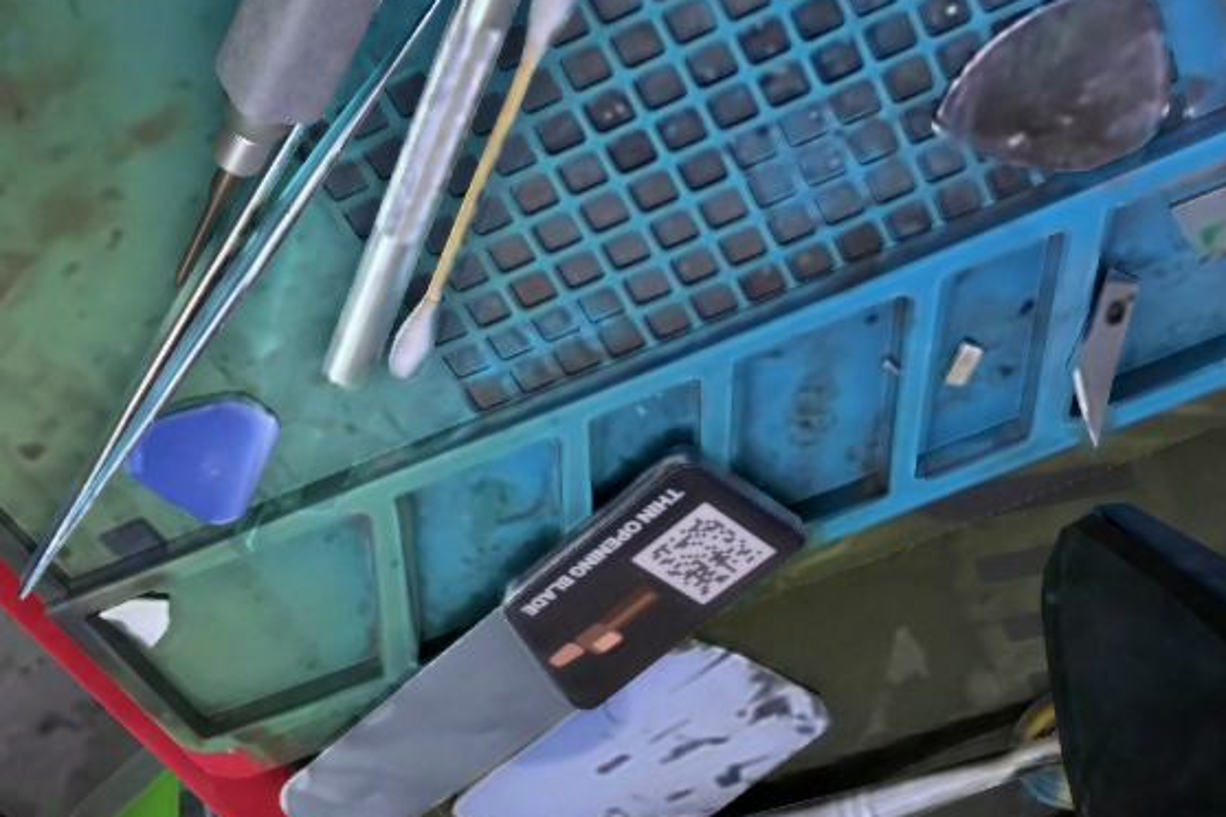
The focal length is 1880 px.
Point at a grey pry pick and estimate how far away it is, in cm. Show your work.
Pixel: (1095, 69)
Opposite edges: (953, 75), (1171, 75)
Size in pixels = 1171 - 953 = 218 px
Actual size ≈ 3.1 cm
Depth = focal length * actual size / size in pixels = 1880 * 3.1 / 218 = 26.7 cm
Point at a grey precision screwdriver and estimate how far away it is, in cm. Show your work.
Pixel: (273, 62)
Opposite edges: (241, 1), (355, 51)
Size in pixels = sqrt((355 - 241)^2 + (51 - 1)^2) = 124 px
Actual size ≈ 1.6 cm
Depth = focal length * actual size / size in pixels = 1880 * 1.6 / 124 = 24.3 cm
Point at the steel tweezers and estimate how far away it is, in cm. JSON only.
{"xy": [150, 385], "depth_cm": 28.7}
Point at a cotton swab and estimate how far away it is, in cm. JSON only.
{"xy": [550, 1], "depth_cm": 24.8}
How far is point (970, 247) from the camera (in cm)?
28.1
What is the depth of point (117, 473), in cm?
31.3
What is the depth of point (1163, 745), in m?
0.122
